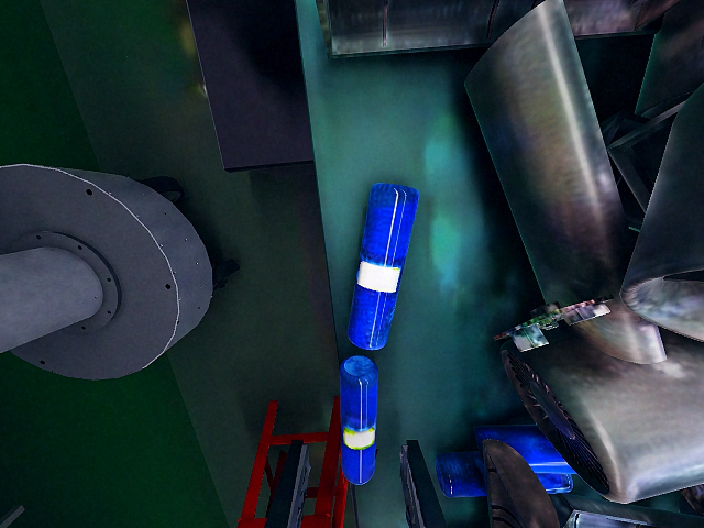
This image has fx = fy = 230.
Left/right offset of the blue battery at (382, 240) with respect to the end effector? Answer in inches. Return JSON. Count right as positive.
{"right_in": 0.4}
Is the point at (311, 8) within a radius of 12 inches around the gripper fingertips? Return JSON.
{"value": true}
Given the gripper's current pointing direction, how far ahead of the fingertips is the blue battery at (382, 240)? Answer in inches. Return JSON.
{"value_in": 0.4}
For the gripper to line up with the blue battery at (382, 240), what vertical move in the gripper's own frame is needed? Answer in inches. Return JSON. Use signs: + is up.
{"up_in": 3.4}
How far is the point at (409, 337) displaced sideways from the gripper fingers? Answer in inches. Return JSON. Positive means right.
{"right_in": 1.0}
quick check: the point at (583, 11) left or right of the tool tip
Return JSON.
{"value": "right"}
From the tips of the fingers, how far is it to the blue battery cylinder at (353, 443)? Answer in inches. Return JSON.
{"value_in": 0.4}
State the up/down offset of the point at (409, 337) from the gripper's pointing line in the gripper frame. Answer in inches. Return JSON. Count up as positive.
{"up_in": 1.5}
